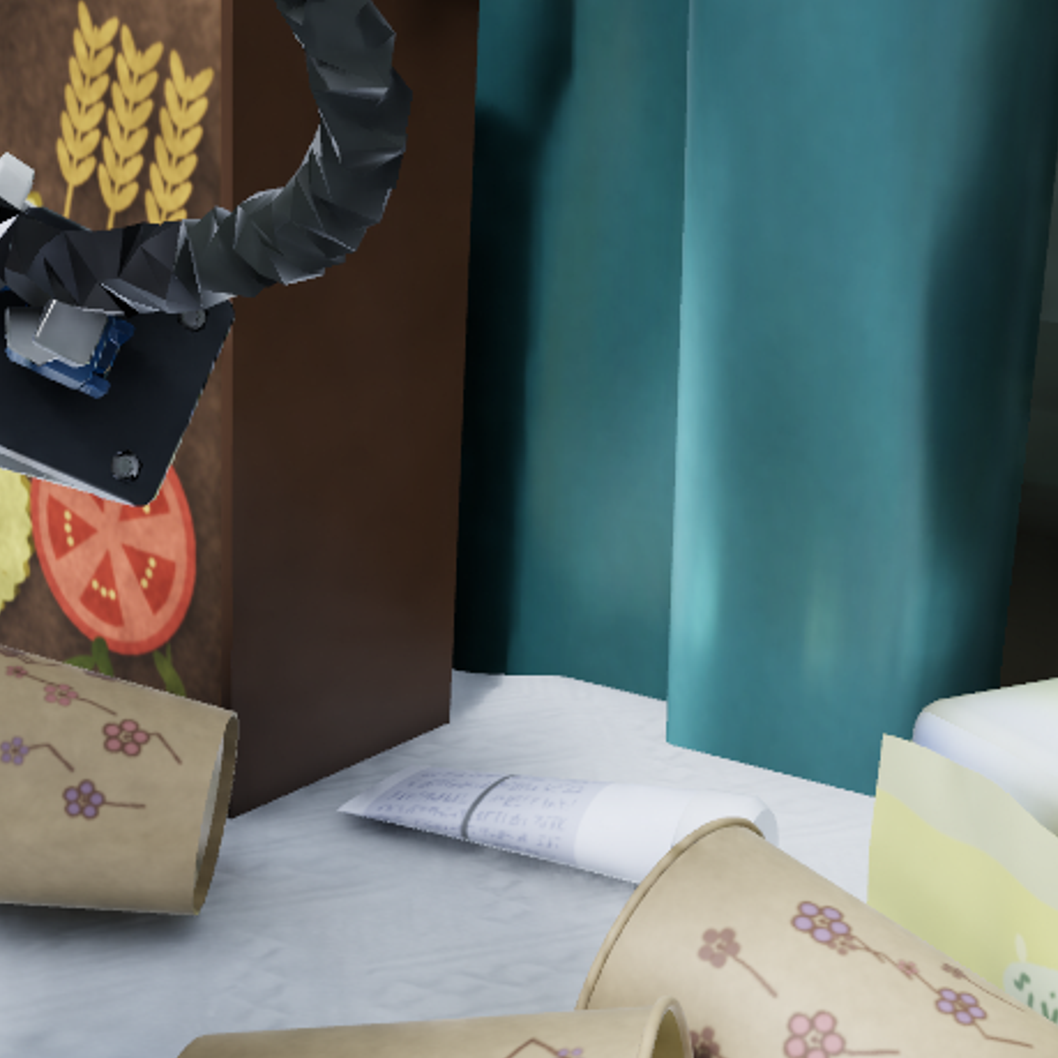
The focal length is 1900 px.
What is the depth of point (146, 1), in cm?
47.3
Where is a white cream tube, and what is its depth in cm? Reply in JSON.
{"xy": [425, 798], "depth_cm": 52.2}
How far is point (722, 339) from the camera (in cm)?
54.4
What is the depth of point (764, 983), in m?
0.346
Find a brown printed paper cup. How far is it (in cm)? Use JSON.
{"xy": [8, 743], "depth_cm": 44.2}
